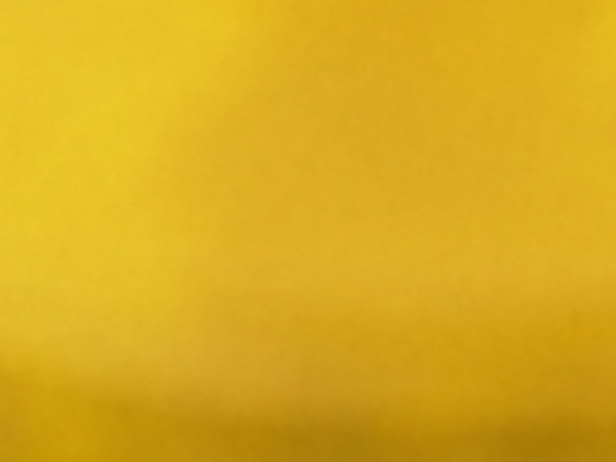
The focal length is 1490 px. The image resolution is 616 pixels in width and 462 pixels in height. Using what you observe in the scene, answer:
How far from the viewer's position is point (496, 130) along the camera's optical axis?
0.099ft

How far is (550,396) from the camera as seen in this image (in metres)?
0.03

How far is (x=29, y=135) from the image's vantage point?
0.03 metres

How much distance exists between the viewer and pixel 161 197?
1.18 inches

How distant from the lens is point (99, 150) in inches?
1.22

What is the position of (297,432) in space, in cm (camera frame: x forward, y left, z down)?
(2.9, 0.0, 0.4)

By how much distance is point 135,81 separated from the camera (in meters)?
0.03

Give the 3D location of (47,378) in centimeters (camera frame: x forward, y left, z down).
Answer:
(3.0, 0.5, 0.3)

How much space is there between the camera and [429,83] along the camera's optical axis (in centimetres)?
3.1

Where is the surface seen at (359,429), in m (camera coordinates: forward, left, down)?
(0.029, -0.001, 0.004)

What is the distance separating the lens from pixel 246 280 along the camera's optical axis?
2.9cm

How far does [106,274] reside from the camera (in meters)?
0.03
